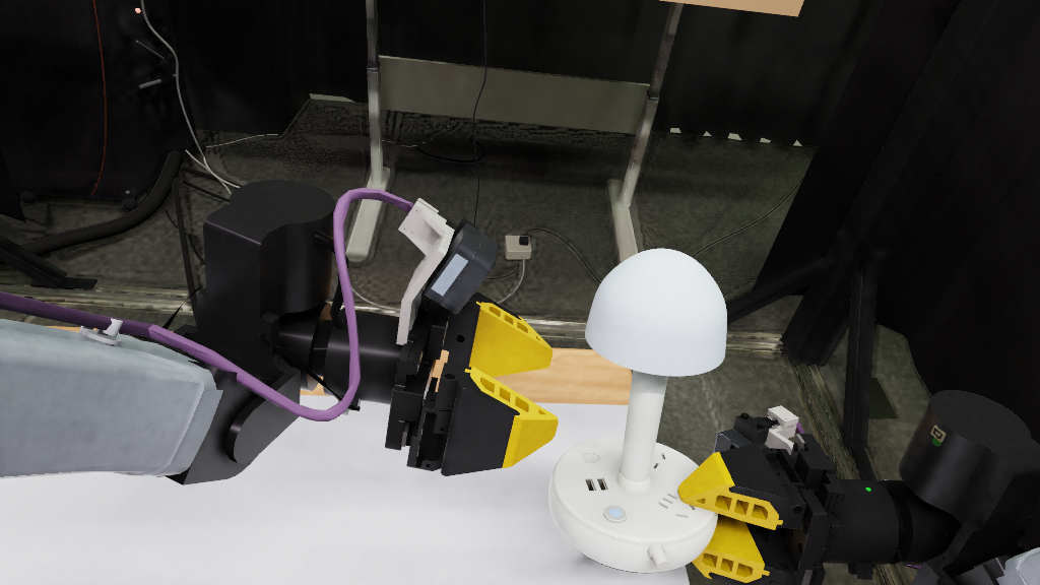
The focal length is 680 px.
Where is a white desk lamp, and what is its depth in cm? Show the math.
Pixel: (627, 524)
Edges: (629, 571), (645, 250)
Apparent size = √((645 - 629)² + (571 - 250)²) = 321 px
Physical size ≈ 20.4 cm
Distance from the camera = focal length · physical size / apparent size = 680 · 20.4 / 321 = 43.2 cm
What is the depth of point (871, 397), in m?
1.59
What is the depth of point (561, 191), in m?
2.10
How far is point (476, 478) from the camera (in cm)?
62.1
